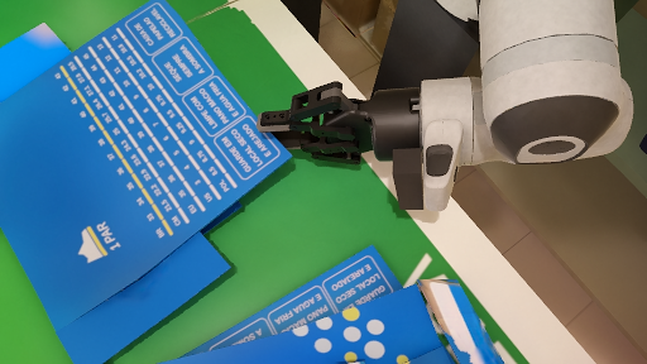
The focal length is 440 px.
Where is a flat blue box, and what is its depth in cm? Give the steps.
Position in the image: (145, 152)
Edge pixels: (7, 238), (224, 78)
Size in the image = sqrt((224 - 7)**2 + (238 - 78)**2) = 270 px
Actual size ~ 29.9 cm
Depth = focal length * actual size / size in the image = 440 * 29.9 / 270 = 48.7 cm
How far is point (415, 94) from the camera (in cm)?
42.6
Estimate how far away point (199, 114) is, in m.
0.518
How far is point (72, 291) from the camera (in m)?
0.450
